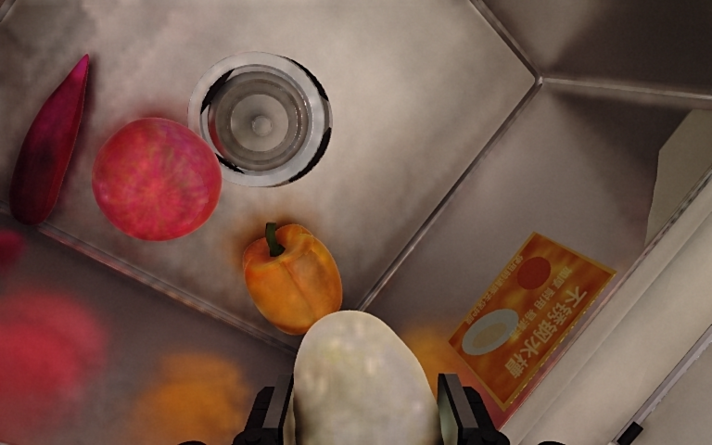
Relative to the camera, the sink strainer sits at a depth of 0.388 m.
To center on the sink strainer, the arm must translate left.
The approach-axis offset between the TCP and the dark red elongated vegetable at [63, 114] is 0.163 m.
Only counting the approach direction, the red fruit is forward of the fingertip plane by 0.147 m.
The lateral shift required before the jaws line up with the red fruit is 0.123 m to the left.
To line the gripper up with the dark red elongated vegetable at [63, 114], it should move 0.202 m to the left and 0.110 m up.
